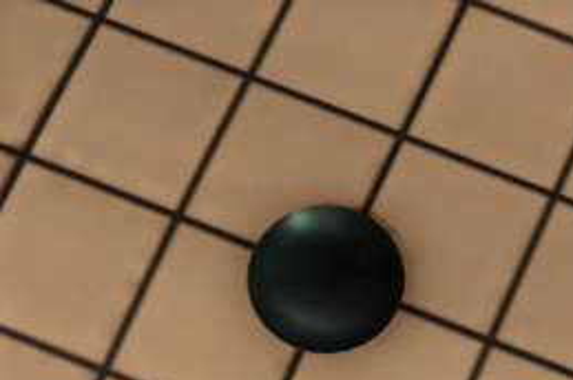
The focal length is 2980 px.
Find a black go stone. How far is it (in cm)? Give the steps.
Position in the image: (321, 297)
Endpoints: (272, 225), (380, 333)
Span in pixels = √((380 - 272)² + (333 - 225)²) = 153 px
Actual span ≈ 2.1 cm
Distance = focal length · actual span / span in pixels = 2980 · 2.1 / 153 = 40.9 cm
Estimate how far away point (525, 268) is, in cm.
40.2
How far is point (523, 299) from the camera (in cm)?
40.0
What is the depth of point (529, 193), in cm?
40.6
